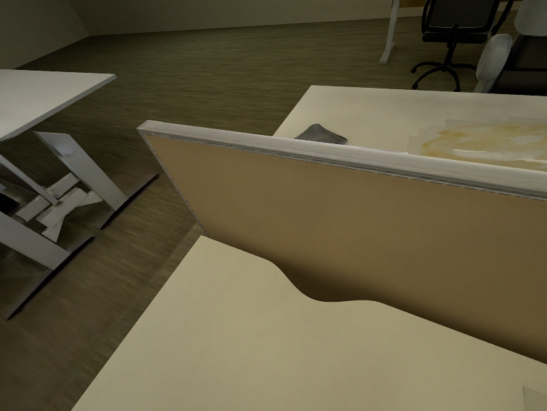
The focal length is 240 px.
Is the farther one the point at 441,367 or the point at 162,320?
the point at 162,320

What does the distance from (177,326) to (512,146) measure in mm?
995

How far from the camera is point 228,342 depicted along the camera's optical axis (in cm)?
48.6

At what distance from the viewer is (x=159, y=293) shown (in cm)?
57.8

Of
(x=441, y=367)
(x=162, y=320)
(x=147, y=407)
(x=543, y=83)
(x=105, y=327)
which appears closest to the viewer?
(x=441, y=367)

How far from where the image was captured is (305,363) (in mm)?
443

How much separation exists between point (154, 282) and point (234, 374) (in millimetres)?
1244

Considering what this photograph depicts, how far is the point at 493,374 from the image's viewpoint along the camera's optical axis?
1.291ft

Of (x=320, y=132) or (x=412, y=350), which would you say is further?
(x=320, y=132)

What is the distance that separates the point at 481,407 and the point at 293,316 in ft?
1.032

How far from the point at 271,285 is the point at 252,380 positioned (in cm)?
17.8

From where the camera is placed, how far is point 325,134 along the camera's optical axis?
0.855 m

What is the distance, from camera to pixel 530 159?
0.652 meters

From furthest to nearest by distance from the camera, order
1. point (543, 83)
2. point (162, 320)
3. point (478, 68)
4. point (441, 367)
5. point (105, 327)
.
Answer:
point (105, 327) → point (478, 68) → point (543, 83) → point (162, 320) → point (441, 367)

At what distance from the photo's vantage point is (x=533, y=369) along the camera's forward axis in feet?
1.280

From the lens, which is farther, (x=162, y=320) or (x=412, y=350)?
(x=162, y=320)

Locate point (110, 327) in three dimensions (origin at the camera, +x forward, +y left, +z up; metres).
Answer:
(1.355, 0.905, -0.679)

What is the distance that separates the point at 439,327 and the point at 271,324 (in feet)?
1.027

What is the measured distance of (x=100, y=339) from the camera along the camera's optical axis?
1323mm

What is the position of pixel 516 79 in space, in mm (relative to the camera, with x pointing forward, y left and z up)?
(834, -830, 430)

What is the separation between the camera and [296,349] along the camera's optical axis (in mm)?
460

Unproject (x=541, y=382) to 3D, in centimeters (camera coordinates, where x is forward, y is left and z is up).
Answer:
(37.9, -41.7, -27.5)

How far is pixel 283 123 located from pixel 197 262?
0.620 metres
